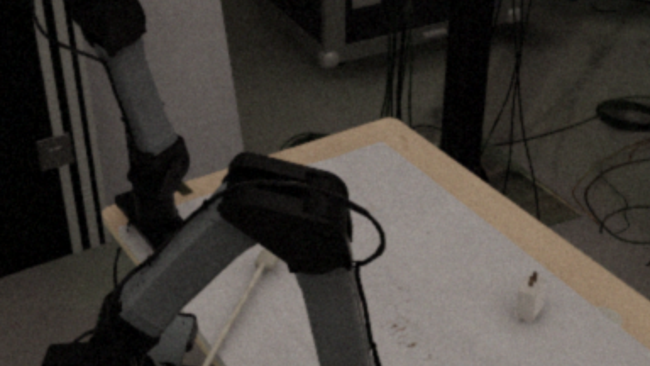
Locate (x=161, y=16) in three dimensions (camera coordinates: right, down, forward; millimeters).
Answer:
(-434, -443, 2916)

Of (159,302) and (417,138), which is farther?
(417,138)

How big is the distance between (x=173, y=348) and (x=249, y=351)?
23.3cm

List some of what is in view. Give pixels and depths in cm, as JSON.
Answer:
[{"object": "white power strip cord", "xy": [264, 258], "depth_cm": 164.5}, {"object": "white usb charger plug", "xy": [530, 292], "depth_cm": 152.8}]

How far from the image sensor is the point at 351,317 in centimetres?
111.1

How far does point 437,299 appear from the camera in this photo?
1.595 meters

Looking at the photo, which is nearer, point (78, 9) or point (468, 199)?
point (78, 9)

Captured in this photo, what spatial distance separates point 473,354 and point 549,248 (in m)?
0.304

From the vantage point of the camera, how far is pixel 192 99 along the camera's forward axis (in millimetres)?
3029

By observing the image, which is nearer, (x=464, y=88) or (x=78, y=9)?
(x=78, y=9)

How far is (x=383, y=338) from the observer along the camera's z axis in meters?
1.524

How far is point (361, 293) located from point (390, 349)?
0.401 metres

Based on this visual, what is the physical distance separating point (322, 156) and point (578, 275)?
51.6cm

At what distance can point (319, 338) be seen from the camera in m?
1.127

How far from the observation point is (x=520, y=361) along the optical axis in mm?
1483

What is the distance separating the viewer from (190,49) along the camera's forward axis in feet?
9.795

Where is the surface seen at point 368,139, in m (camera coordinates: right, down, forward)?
(0.078, -0.078, 2.009)

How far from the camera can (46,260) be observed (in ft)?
9.131
